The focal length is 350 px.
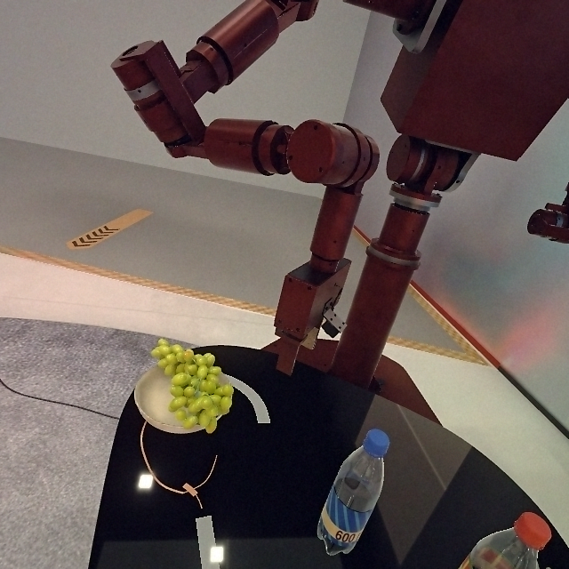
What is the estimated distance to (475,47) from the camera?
59.3 centimetres

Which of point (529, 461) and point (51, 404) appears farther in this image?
point (529, 461)

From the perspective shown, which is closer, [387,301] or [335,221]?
[335,221]

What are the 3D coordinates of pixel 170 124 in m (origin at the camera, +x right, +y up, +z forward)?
(-0.160, 0.225, 0.494)

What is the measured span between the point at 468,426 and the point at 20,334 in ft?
6.043

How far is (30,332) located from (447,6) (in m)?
1.657

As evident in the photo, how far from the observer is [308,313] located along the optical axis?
0.423m

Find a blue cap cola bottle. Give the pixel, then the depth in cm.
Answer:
(357, 500), 47.8 cm

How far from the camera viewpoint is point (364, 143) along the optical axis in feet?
1.209

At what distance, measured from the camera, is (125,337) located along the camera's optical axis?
150.5 centimetres

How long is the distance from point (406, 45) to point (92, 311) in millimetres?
1591

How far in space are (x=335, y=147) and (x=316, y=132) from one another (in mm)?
26

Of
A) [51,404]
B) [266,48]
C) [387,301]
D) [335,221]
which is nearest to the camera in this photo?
[335,221]

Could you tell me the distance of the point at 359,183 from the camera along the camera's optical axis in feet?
1.362

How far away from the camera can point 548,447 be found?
1447 mm

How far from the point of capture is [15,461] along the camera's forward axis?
94.5cm

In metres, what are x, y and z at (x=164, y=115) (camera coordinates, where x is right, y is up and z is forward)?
(-0.164, 0.233, 0.485)

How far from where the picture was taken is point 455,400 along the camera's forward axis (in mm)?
1601
